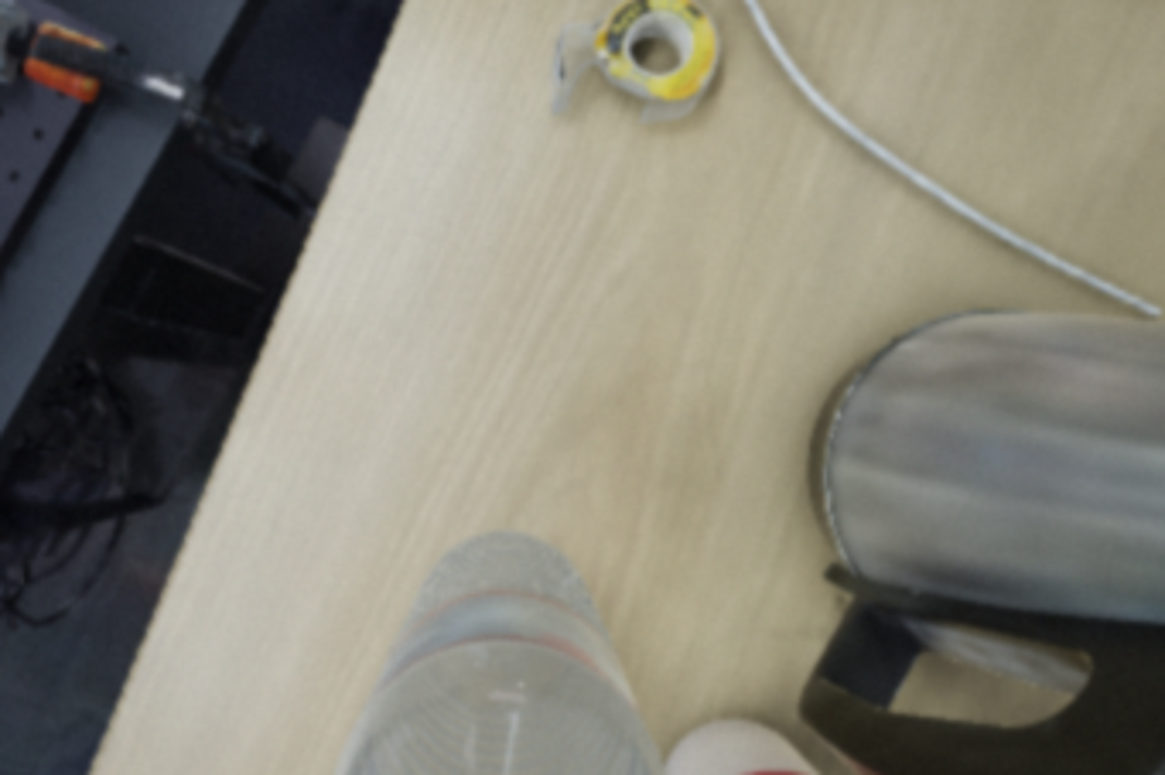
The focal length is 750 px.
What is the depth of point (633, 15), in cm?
33.5
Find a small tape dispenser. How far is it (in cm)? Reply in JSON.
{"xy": [654, 11], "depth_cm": 33.5}
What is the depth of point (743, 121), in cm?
35.2
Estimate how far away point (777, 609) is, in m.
0.343
